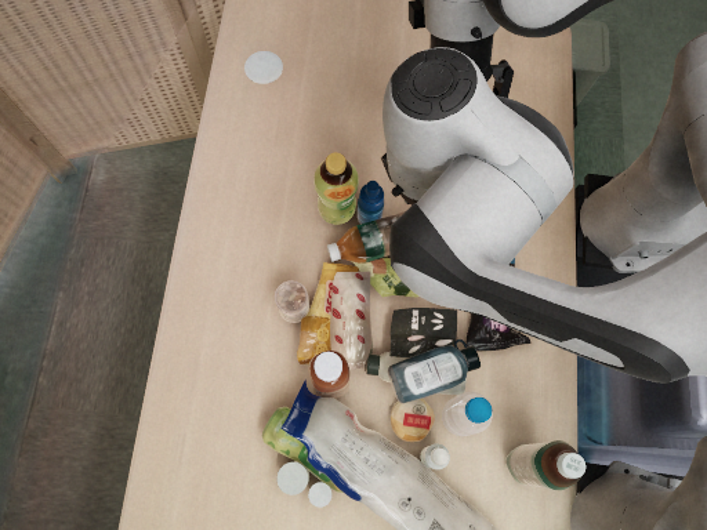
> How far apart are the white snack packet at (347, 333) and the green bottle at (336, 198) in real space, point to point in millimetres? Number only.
215
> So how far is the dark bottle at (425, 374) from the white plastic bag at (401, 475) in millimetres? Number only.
150
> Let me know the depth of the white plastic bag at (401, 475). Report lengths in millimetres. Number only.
881
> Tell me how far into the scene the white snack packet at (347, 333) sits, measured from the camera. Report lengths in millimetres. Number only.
981
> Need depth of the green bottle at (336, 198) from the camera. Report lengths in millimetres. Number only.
968
